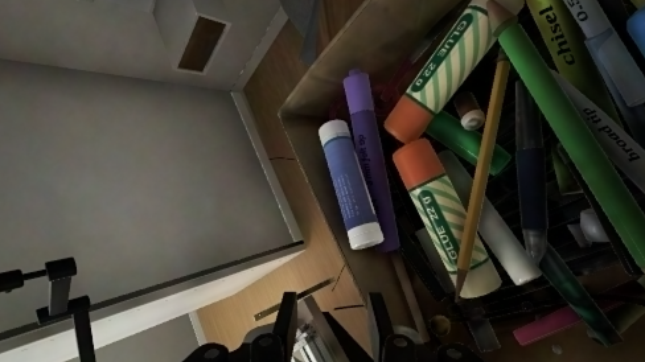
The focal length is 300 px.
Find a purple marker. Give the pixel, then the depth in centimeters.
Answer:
(377,171), 20.8 centimeters

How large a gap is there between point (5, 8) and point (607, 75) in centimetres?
176.4

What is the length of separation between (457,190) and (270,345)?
14.8cm

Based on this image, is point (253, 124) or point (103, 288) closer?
point (103, 288)

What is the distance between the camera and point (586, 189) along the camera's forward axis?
147 mm

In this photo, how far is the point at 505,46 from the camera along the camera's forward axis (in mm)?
165

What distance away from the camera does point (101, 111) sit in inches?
57.88

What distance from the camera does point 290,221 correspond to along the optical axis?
179.8cm

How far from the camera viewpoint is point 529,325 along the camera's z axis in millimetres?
163

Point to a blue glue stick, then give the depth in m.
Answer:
[349, 194], 0.200 m

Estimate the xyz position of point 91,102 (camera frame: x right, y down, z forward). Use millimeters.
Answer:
(-1074, -362, 1467)

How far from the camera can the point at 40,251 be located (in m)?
1.07

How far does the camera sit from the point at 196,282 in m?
1.32

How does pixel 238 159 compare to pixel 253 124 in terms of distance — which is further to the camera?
pixel 253 124

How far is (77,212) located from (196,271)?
504mm

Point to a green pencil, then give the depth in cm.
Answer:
[529, 58], 15.6 cm

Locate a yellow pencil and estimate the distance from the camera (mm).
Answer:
[489,140], 175 mm

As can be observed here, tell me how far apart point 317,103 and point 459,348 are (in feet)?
0.64

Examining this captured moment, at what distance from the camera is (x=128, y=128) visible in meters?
1.51

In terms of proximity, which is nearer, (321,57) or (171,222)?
(321,57)

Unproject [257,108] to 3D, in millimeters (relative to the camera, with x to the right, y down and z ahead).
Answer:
(-420, -459, 2001)
